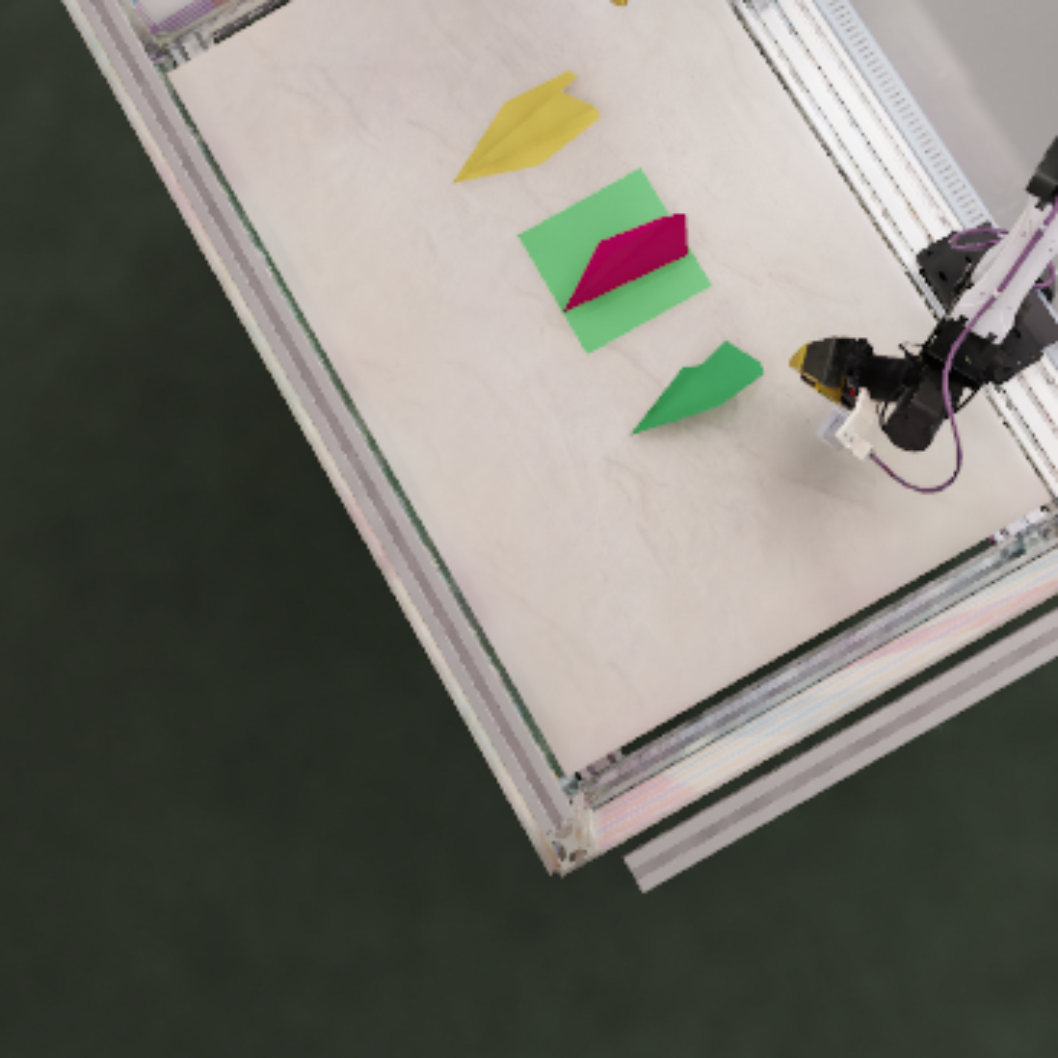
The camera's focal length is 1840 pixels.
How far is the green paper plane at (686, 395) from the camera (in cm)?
240.0
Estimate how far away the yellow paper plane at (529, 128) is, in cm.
248.4
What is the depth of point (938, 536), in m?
2.348
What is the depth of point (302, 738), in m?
3.137
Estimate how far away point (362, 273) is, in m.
2.491
